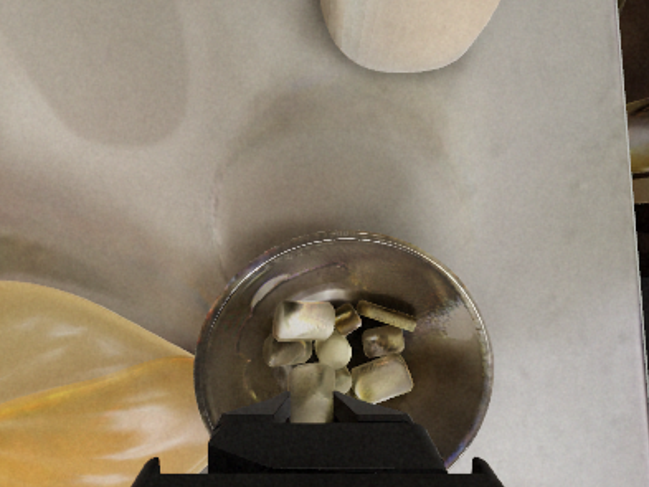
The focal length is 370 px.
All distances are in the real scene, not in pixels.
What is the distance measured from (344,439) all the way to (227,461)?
1.43 inches

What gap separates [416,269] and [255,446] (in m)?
0.118

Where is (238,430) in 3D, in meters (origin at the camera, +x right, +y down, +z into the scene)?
(-0.028, 0.061, 0.115)

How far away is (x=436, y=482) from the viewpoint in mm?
96

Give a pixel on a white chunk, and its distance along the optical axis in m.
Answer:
(397, 380), 0.207 m

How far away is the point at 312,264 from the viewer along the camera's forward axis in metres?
0.205

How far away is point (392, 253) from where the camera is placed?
189mm

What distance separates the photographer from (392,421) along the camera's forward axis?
12.2cm

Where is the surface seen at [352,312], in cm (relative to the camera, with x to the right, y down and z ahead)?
(1.5, 4.3, 21.5)

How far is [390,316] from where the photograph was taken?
215 mm

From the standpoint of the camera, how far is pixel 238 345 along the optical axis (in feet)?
0.667

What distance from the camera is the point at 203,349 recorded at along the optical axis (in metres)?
0.177

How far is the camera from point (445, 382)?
0.210 metres

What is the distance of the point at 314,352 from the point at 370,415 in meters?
0.109
